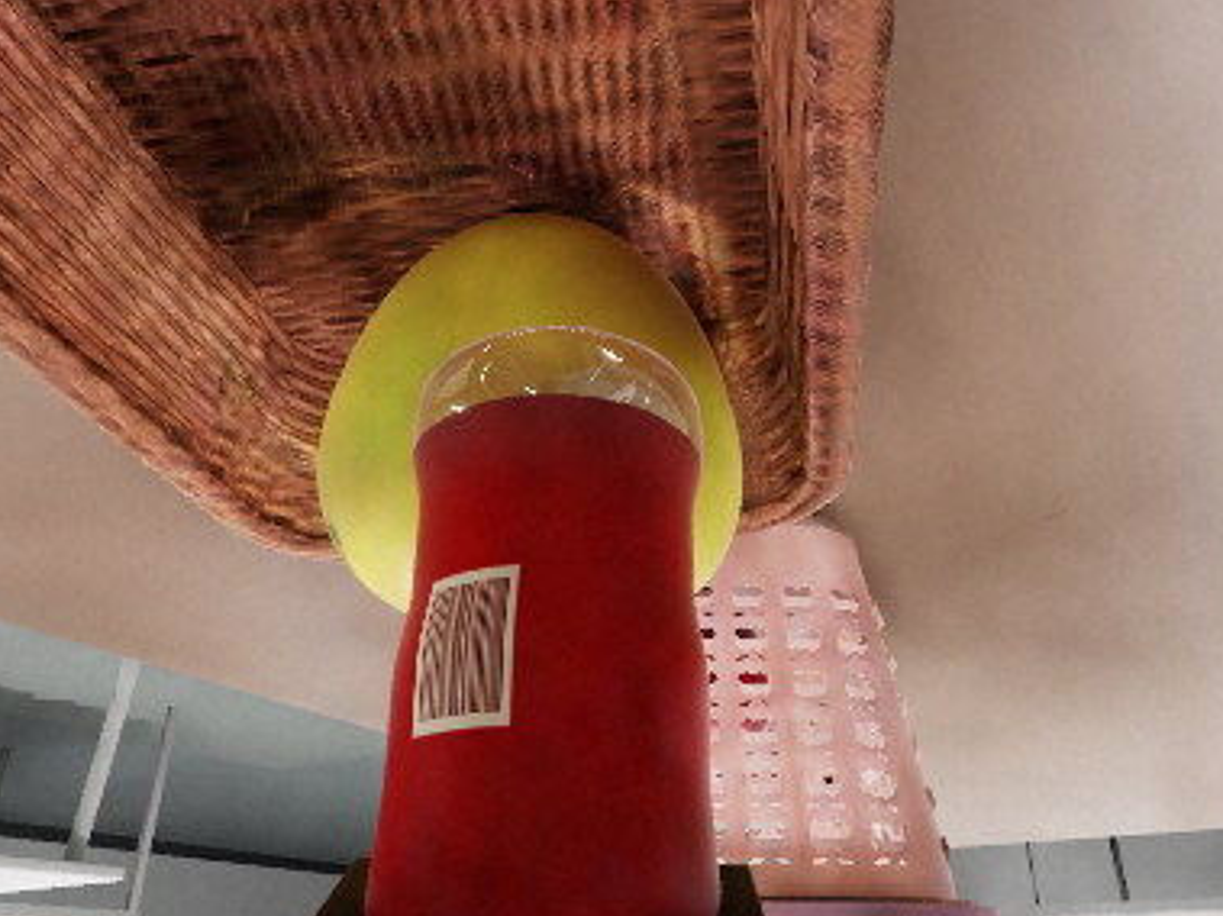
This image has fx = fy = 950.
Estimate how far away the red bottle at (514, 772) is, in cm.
13.7
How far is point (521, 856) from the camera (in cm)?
12.0
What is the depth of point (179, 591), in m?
0.522
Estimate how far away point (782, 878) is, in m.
0.339
